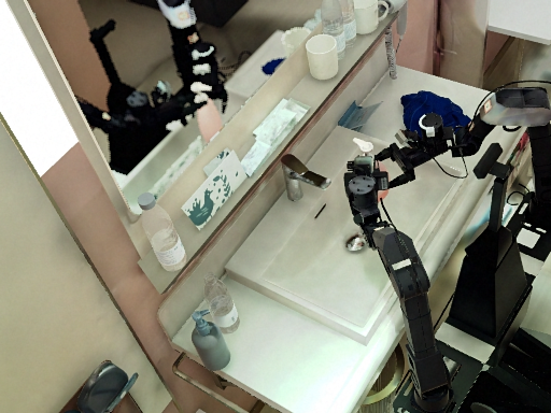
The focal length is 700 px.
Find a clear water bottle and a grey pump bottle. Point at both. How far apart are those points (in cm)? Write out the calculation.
Clear water bottle: pixel (172, 256), depth ≈ 150.3 cm
Grey pump bottle: pixel (207, 346), depth ≈ 163.5 cm
Difference across the image ≈ 23.0 cm
Depth difference = 163.5 − 150.3 = 13.2 cm
Distance = √(difference across the image² + depth difference²) = √(23.0² + 13.2²) = 26.5 cm
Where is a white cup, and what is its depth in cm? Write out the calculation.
Location: (324, 62)
Edges: (320, 34), (323, 79)
Apparent size = √((323 − 320)² + (79 − 34)²) = 45 px
Physical size ≈ 11.9 cm
Distance = focal length × physical size / apparent size = 700 × 11.9 / 45 = 185.1 cm
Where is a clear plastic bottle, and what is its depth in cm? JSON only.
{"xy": [228, 313], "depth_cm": 172.0}
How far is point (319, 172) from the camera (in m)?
2.02
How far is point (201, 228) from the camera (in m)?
1.61
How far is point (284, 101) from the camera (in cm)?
183.9
